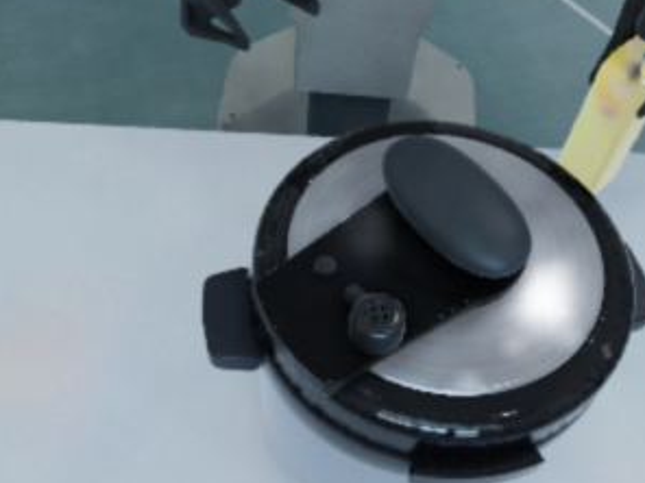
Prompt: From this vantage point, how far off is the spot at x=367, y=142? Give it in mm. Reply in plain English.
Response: Maybe 561 mm.

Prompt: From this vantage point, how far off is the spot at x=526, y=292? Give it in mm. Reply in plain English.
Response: Maybe 484 mm.

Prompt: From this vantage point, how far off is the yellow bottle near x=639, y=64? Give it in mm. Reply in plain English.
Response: Maybe 621 mm.

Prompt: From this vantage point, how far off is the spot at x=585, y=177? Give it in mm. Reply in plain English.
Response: Maybe 727 mm.

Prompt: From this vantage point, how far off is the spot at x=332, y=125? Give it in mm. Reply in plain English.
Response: Maybe 1198 mm.

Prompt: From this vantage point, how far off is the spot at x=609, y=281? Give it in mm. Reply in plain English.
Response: Maybe 503 mm.

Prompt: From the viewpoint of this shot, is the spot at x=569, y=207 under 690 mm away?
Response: yep

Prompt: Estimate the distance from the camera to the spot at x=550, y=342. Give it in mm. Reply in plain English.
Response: Close to 471 mm.

